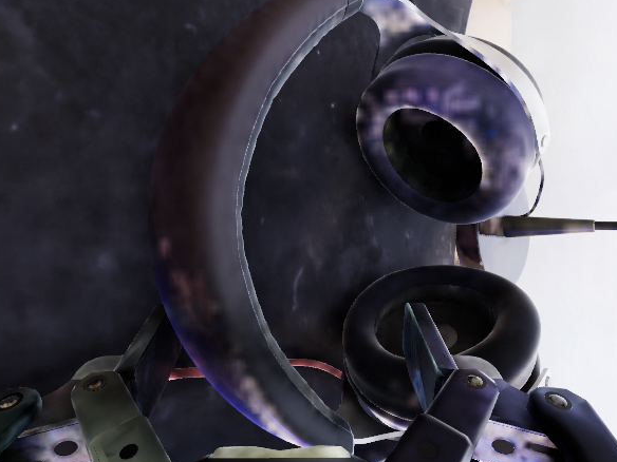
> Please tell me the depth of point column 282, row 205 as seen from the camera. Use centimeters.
about 20.4 centimeters
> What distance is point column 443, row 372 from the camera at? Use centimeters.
about 10.8 centimeters
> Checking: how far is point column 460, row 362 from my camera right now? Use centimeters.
about 11.4 centimeters
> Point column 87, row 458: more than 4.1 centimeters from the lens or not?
yes
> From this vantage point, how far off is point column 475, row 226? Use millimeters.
about 315 millimeters
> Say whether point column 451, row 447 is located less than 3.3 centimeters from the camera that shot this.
no
